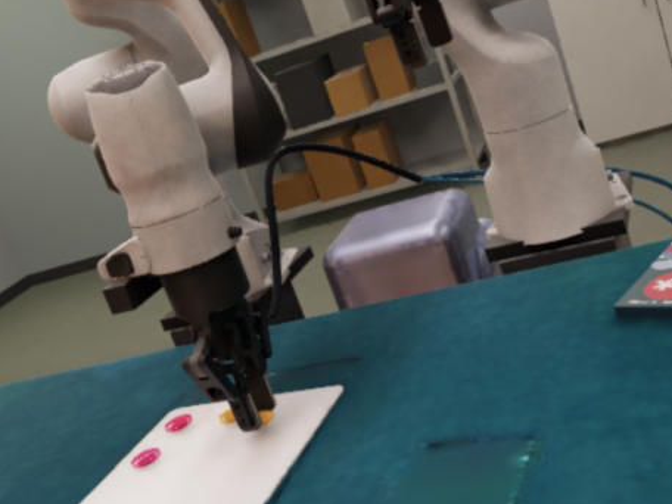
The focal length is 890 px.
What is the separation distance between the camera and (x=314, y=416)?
2.823 feet

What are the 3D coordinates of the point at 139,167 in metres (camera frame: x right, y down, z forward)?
(-0.167, -0.072, 0.760)

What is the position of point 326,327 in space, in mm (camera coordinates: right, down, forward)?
(-12, 92, 1090)

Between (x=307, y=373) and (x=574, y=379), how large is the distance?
1.048ft

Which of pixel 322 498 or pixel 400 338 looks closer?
pixel 322 498

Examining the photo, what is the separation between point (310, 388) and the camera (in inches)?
36.86

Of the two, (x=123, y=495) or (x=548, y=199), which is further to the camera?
(x=548, y=199)

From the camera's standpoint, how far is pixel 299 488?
2.459 feet

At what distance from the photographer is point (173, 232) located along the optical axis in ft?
2.544

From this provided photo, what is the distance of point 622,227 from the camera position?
104.0 centimetres

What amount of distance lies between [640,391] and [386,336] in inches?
13.57

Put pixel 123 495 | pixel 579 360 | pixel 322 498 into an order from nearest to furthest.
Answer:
pixel 322 498 → pixel 579 360 → pixel 123 495

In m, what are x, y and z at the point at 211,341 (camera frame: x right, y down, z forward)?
(-0.112, 0.080, 0.807)

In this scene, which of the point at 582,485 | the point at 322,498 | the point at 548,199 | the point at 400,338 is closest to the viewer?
the point at 582,485

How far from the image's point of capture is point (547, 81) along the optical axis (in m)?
1.030

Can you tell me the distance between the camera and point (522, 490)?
2.090ft

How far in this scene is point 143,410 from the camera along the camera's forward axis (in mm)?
1044

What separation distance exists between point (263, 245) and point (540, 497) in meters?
0.778

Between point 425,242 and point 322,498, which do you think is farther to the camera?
point 425,242

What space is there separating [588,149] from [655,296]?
295 mm

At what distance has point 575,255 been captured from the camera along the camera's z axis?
106.2 centimetres

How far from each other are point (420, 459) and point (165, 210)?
0.982 feet

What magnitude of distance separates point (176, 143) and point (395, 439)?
0.315 metres
